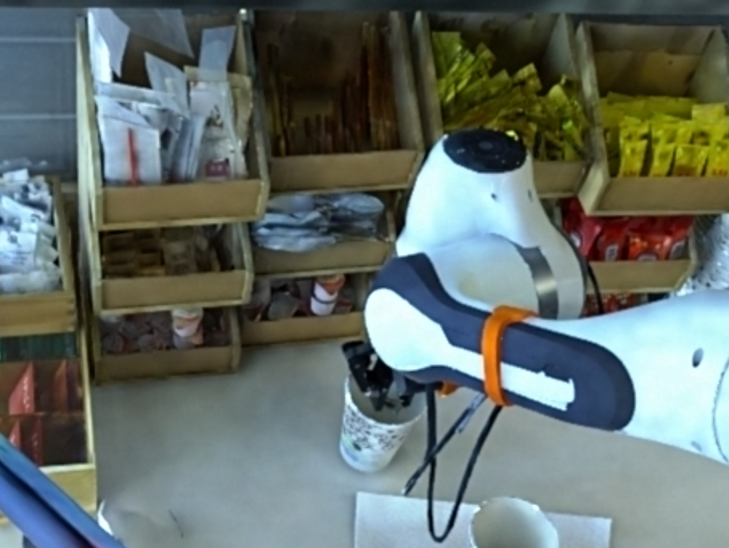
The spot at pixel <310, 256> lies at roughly 120.3 centimeters from the camera.
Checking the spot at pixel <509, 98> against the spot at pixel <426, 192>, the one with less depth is the spot at pixel <426, 192>.
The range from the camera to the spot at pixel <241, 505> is 116.9 centimeters.
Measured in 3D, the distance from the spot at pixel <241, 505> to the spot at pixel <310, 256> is 27.7 centimeters.
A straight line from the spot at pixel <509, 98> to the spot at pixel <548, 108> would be 4.1 centimeters long.
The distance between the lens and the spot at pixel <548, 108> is 114.4 centimeters.
